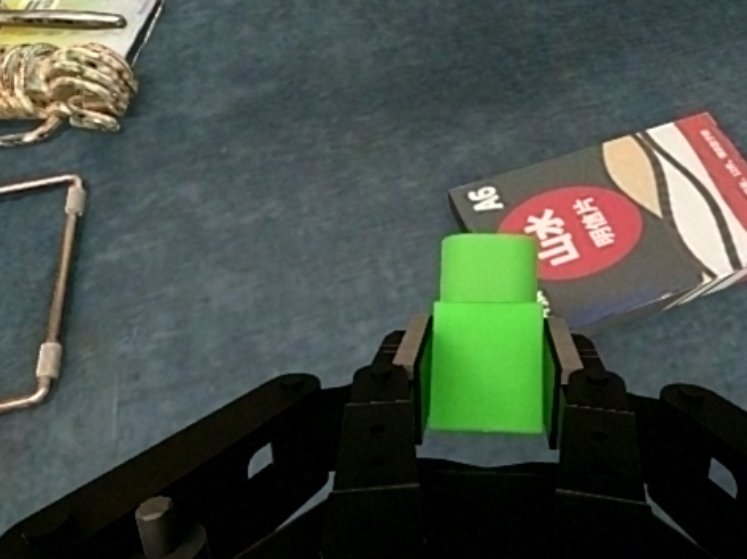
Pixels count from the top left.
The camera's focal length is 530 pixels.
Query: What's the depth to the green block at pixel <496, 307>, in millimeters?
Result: approx. 150 mm
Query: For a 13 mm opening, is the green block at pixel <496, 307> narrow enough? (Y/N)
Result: N
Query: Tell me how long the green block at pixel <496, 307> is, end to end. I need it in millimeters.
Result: approx. 56 mm
